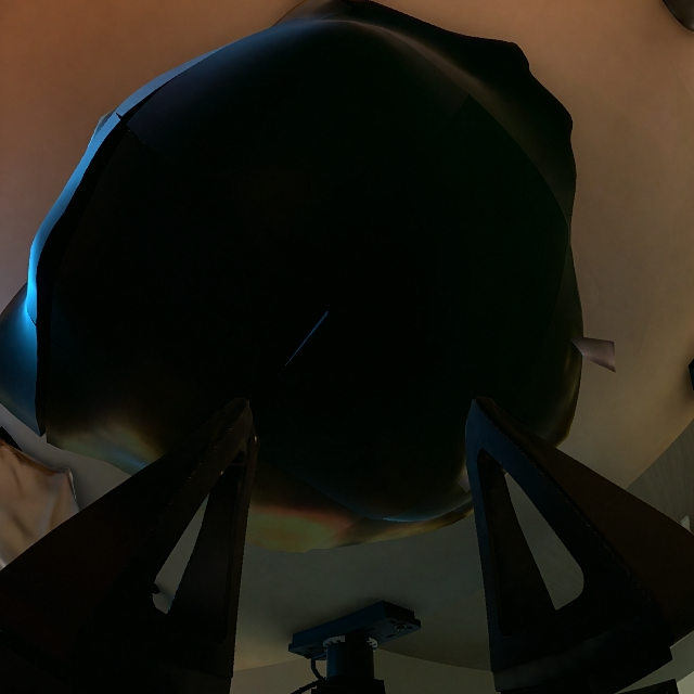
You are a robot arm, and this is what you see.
Question: Does the end effector need a leftward or rightward shift to align with pixel <22, 124>?
Answer: Left.

Question: What is the fingertip distance to pixel <179, 135> in inches?
Answer: Approx. 3.8 in.

Question: Checking alignment with pixel <604, 121>: does the arm go left or right?
Answer: Right.

Question: In the approach direction, what's the distance between the fingertips and pixel <22, 124> in inches?
Answer: Approx. 6.6 in.

